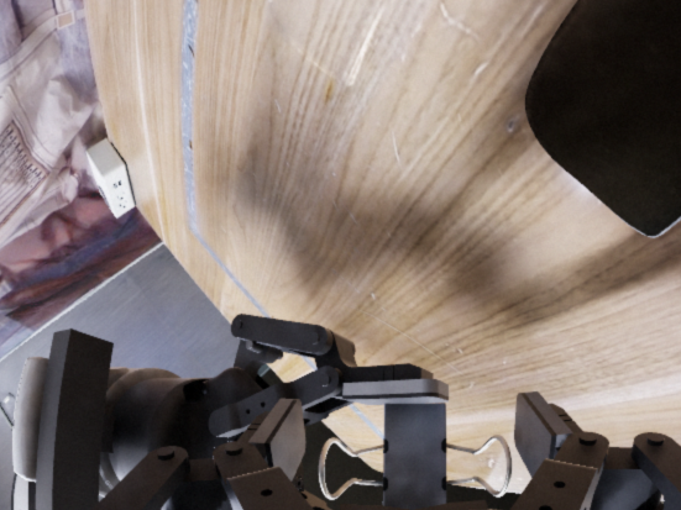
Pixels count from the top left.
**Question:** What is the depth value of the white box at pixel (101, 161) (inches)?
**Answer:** Approx. 23.4 inches.

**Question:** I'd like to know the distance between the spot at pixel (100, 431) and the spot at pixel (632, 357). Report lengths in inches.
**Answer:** Approx. 10.0 inches.

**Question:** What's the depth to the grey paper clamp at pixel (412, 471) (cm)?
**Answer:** Approx. 14.6 centimetres.

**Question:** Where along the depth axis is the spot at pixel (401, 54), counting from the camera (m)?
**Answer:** Approx. 0.159 metres.

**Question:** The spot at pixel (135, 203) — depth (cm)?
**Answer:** Approx. 72.3 centimetres.

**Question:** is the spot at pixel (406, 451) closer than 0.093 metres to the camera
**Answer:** No.

